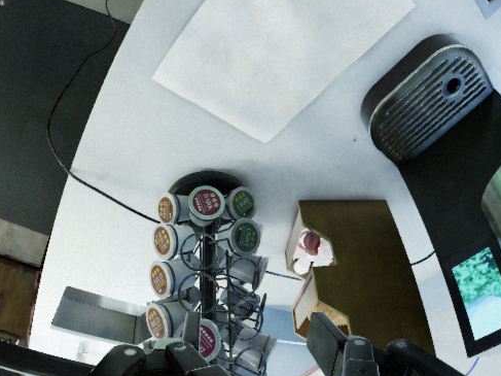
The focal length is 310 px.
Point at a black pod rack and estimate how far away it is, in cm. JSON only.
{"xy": [209, 252], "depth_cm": 46.4}
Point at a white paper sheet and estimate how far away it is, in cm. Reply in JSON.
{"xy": [336, 14], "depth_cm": 27.8}
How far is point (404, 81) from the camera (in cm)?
30.0
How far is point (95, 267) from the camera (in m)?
0.729
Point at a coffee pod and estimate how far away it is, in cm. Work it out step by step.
Position in the image: (238, 203)
Edge pixels: (231, 192), (254, 215)
Span in pixels = sqrt((254 - 231)**2 + (215 - 192)**2) = 33 px
Physical span ~ 4.9 cm
Depth = focal length * physical span / span in pixels = 310 * 4.9 / 33 = 46.0 cm
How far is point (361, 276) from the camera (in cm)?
43.8
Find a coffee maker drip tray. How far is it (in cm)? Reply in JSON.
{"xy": [414, 57], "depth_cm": 29.1}
